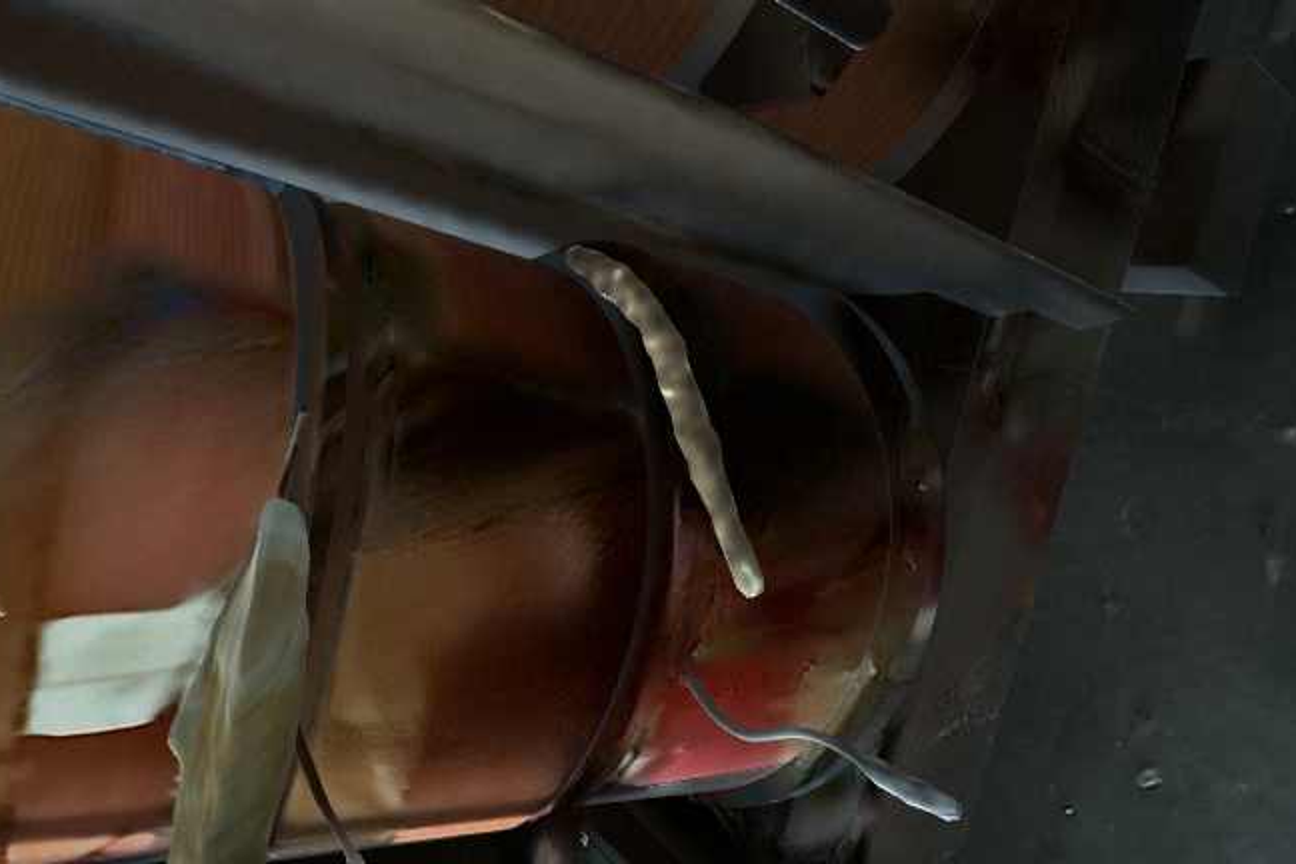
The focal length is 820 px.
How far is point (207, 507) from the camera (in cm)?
18.6
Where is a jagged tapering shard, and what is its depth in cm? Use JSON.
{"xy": [261, 687], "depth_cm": 14.4}
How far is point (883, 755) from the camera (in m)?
0.347
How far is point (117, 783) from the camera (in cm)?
19.4
